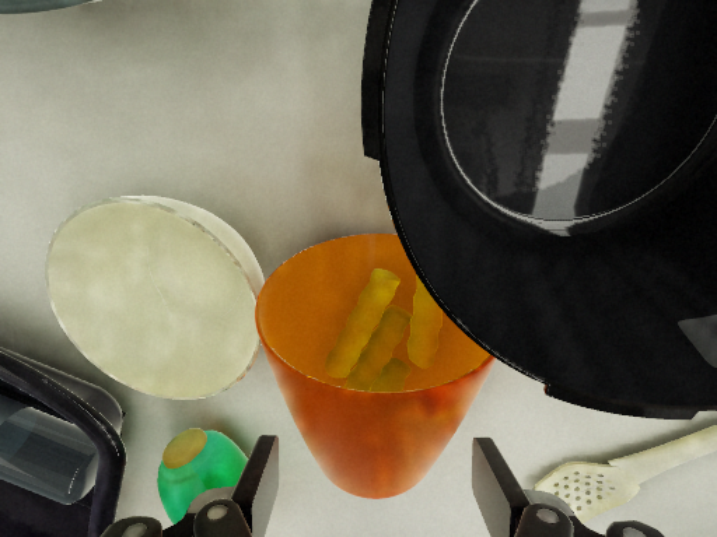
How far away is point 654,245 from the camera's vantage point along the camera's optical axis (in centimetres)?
13.4

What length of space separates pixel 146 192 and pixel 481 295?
0.143m

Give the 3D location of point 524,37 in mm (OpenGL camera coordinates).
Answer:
(52, 72, -128)

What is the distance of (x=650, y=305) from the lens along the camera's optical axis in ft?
0.368

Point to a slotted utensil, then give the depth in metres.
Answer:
(609,478), 0.191 metres

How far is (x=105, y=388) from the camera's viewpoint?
221 mm

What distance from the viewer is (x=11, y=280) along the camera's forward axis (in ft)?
0.656

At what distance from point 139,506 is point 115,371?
15.1cm

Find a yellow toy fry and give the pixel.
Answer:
(378, 337)

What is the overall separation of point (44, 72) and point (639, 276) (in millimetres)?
222

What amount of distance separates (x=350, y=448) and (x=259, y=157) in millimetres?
109

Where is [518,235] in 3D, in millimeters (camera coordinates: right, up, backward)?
(59, 12, -152)

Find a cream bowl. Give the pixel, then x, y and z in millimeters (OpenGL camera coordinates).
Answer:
(115, 288), at (-104, -9, -175)

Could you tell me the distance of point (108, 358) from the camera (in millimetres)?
167

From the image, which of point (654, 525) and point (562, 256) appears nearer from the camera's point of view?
point (562, 256)

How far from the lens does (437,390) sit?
0.100 meters

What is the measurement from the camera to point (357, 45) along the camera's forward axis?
0.453ft

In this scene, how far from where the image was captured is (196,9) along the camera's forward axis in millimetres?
140

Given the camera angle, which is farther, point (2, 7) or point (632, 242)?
point (632, 242)

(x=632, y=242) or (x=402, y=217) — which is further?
(x=632, y=242)
